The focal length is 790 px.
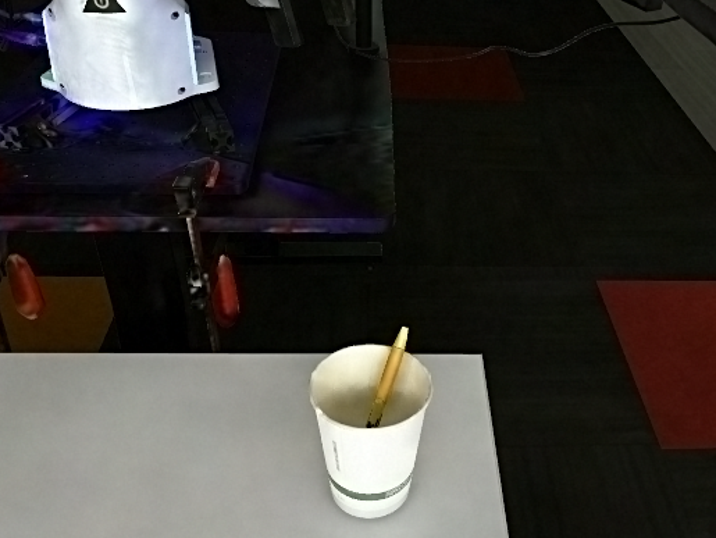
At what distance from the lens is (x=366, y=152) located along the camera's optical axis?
2.984ft

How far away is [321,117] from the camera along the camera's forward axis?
3.234 ft

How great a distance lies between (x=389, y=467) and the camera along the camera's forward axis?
560 mm

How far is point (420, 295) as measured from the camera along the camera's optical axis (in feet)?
6.710

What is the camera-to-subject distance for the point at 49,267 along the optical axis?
2163 mm

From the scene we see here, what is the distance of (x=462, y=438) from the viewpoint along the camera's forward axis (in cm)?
66.2

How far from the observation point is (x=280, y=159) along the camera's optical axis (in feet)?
2.934

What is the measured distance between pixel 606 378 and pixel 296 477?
51.21 inches

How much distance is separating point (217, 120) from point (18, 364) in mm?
328

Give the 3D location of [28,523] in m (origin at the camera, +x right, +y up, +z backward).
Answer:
(-0.235, -0.185, -0.608)

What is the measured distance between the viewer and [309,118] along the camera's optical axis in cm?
98.2

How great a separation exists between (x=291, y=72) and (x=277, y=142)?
0.211 m

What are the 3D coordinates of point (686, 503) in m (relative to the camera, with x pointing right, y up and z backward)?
(0.645, -0.462, -1.472)

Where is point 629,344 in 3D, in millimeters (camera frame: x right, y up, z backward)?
(670, -185, -1869)

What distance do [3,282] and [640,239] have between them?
5.662ft

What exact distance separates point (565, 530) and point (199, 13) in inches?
43.56

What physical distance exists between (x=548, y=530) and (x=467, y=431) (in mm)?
883

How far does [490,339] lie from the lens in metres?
1.893
